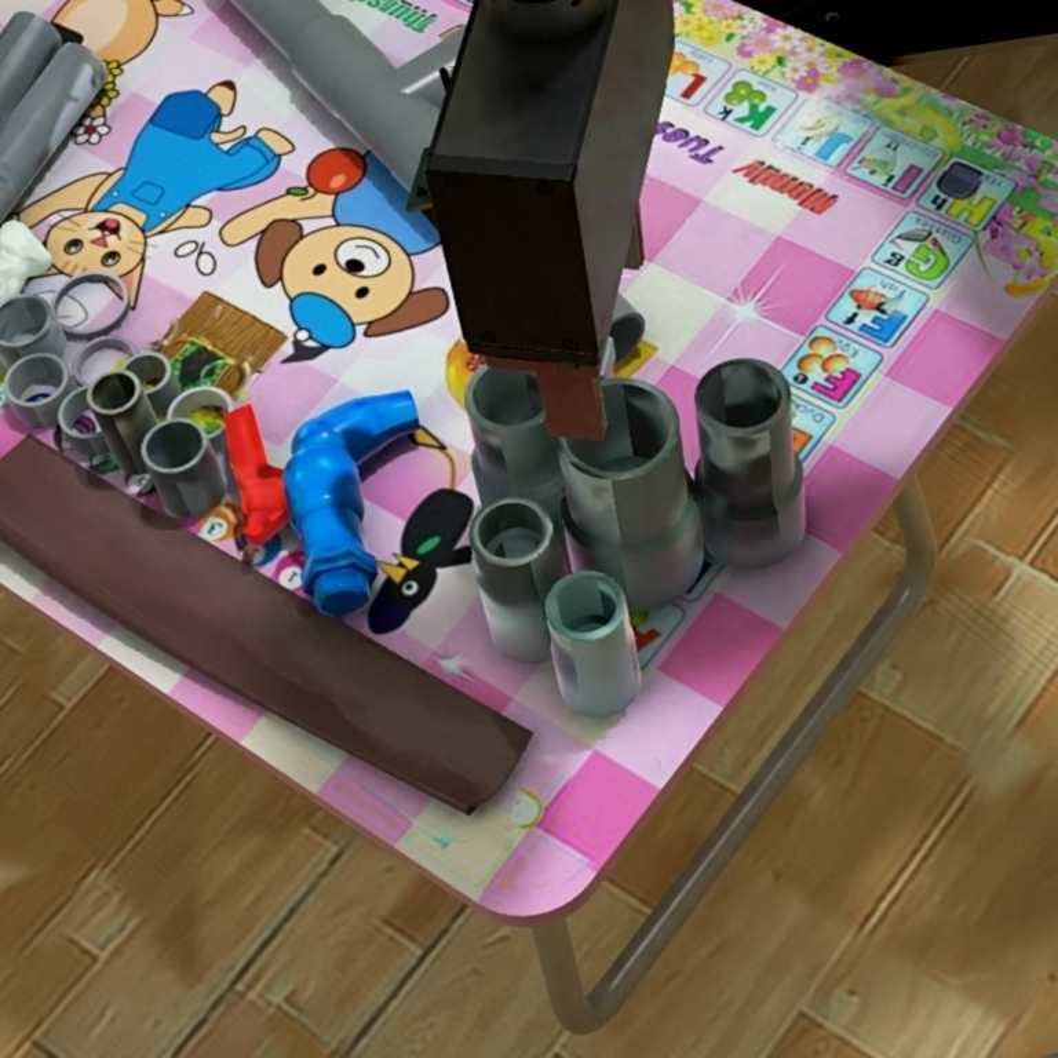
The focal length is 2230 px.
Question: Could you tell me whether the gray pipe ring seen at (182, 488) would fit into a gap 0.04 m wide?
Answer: yes

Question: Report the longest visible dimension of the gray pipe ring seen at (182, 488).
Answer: 0.044 m

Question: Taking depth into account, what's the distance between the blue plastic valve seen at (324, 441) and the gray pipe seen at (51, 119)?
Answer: 0.254 m

